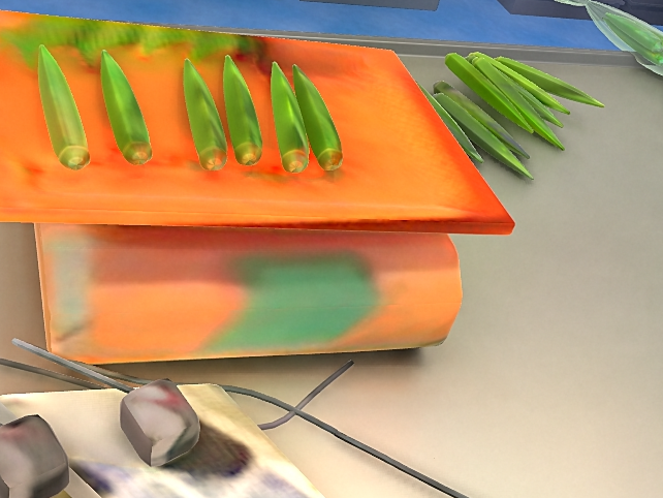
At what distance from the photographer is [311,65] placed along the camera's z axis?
23.49 inches

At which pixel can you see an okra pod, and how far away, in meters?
(526,112), 0.813 meters

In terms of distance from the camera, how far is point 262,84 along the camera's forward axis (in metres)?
0.564

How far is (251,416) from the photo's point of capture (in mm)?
469

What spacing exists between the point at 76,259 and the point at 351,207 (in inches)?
6.52

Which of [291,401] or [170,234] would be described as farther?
[291,401]

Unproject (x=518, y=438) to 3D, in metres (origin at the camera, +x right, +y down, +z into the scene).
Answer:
(0.127, 0.128, 0.499)

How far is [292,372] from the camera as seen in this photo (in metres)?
0.503

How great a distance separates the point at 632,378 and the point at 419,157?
23.7 cm

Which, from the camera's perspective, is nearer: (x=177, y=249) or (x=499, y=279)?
(x=177, y=249)

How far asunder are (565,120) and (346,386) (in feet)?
1.657

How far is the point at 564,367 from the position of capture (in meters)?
0.559

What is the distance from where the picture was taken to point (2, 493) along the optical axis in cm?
34.8

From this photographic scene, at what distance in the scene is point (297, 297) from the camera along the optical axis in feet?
1.519

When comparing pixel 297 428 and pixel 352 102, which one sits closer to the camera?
pixel 297 428

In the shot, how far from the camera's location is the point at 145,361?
0.467 m

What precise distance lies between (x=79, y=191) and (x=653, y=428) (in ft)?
1.385

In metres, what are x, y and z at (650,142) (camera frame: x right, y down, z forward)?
(0.372, -0.125, 0.864)
